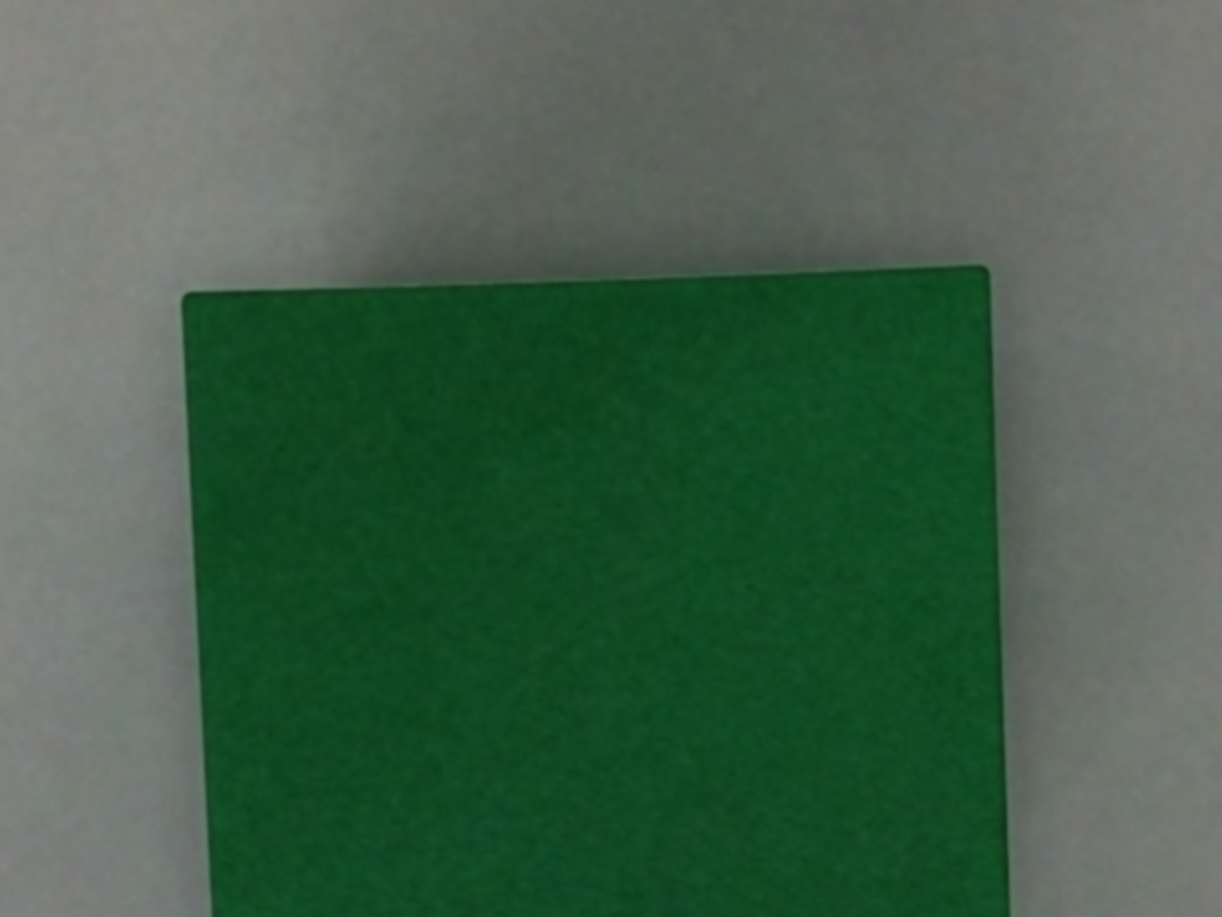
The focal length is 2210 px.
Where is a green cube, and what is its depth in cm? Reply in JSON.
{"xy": [652, 622], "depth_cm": 13.6}
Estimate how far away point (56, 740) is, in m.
0.185
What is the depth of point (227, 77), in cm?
18.2
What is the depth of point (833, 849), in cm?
13.7
